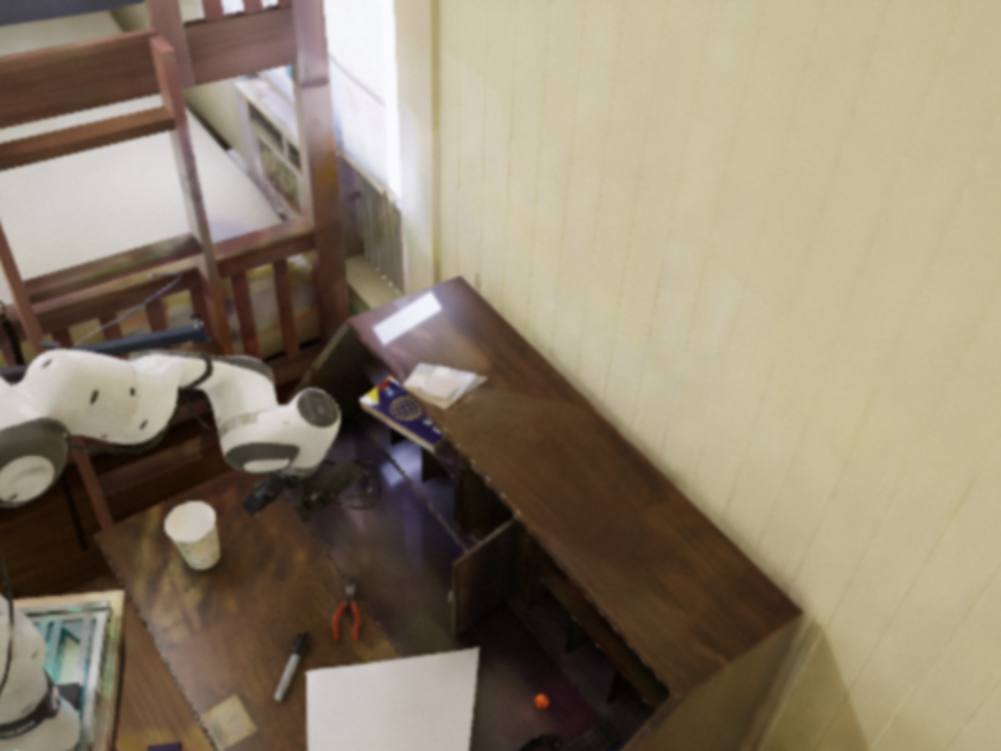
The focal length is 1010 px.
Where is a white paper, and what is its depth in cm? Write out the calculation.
Position in the image: (362, 723)
Opposite edges: (308, 732), (471, 728)
Apparent size = sqrt((471 - 308)^2 + (732 - 728)^2) = 163 px
Actual size ≈ 27.0 cm
Distance from the camera = focal length * actual size / apparent size = 1010 * 27.0 / 163 = 167.3 cm
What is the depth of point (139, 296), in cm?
224.6
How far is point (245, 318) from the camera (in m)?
2.47
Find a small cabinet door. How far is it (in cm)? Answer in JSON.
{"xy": [477, 585], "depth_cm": 177.2}
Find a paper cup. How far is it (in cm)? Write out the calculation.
Position in the image: (199, 551)
Opposite edges: (187, 503), (196, 569)
Apparent size = sqrt((196 - 187)^2 + (569 - 503)^2) = 67 px
Actual size ≈ 12.4 cm
Distance from the camera = focal length * actual size / apparent size = 1010 * 12.4 / 67 = 186.9 cm
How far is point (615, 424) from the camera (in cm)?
191.6
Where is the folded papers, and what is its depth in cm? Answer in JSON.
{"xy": [428, 384], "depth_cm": 188.6}
